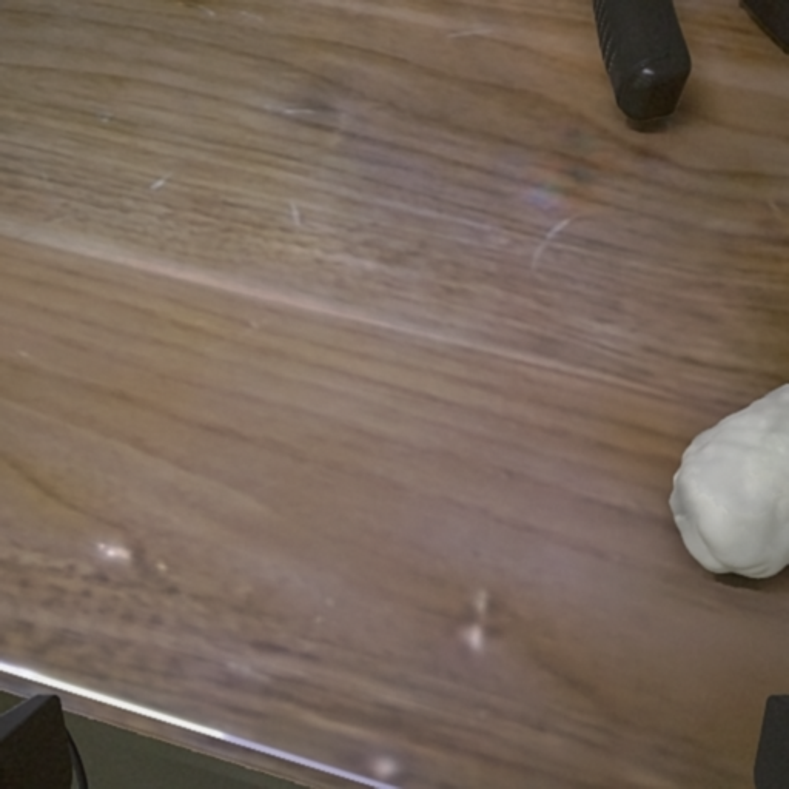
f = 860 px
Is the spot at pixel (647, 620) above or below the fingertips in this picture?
In the picture, the spot at pixel (647, 620) is above the fingertips.
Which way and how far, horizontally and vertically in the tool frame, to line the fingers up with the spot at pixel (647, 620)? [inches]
Move the gripper 2.1 in to the right and 1.4 in down.
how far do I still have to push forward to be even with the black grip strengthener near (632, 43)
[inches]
About 6.5 in along the axis.
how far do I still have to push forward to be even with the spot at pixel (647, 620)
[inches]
About 2.8 in along the axis.
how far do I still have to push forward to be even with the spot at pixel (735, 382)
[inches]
About 4.5 in along the axis.
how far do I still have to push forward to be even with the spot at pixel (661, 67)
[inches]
About 6.3 in along the axis.
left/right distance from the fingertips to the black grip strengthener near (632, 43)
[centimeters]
It comes to 6.2 cm to the right.
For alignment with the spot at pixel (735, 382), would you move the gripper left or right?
Right for the spot at pixel (735, 382).
